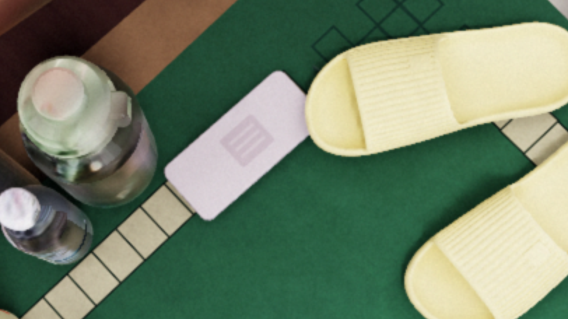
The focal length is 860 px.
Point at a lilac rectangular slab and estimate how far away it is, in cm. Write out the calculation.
Location: (283, 105)
Opposite edges: (183, 197), (303, 92)
Size in pixels = sqrt((303 - 183)^2 + (197 - 92)^2) = 159 px
Physical size: about 15.2 cm
Depth = focal length * physical size / size in pixels = 860 * 15.2 / 159 = 82.2 cm
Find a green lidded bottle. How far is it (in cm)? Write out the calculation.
Location: (122, 147)
Opposite edges: (31, 159), (139, 105)
Size in pixels = sqrt((139 - 31)^2 + (159 - 105)^2) = 121 px
Physical size: about 9.6 cm
Depth = focal length * physical size / size in pixels = 860 * 9.6 / 121 = 68.2 cm
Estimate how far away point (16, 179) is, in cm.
73.5
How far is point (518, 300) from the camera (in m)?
0.759
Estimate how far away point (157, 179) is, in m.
0.835
